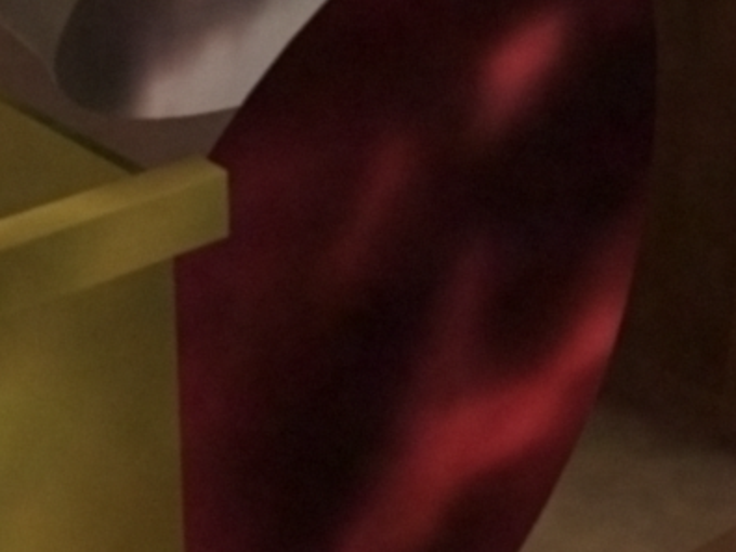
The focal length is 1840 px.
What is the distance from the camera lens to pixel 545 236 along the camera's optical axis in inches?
18.16

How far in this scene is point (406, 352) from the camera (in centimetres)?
44.0

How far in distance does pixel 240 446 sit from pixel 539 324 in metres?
0.10

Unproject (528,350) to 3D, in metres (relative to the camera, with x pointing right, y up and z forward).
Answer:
(0.041, -0.019, 0.474)

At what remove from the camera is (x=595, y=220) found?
18.62 inches

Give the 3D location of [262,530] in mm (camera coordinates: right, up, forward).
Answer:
(-24, -58, 428)

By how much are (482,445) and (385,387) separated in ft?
0.15

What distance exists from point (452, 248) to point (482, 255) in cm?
1.2

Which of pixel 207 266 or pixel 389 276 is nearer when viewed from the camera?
pixel 207 266

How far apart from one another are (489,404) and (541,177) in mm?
61

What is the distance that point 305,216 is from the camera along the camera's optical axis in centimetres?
40.0

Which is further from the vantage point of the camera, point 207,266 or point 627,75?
point 627,75

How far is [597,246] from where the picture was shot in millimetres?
478

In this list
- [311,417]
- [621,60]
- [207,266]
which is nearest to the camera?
[207,266]

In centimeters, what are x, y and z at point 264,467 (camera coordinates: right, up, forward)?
(-2.3, -4.3, 42.1)

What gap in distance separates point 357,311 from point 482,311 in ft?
0.14

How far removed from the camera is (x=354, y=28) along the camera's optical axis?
1.277 ft

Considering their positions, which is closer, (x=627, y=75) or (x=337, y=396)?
(x=337, y=396)

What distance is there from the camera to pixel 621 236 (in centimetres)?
48.4

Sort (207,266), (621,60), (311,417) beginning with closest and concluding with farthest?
(207,266) < (311,417) < (621,60)

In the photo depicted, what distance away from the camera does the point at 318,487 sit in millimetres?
436

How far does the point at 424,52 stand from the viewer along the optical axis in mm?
407

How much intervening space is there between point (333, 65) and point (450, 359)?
0.312 ft
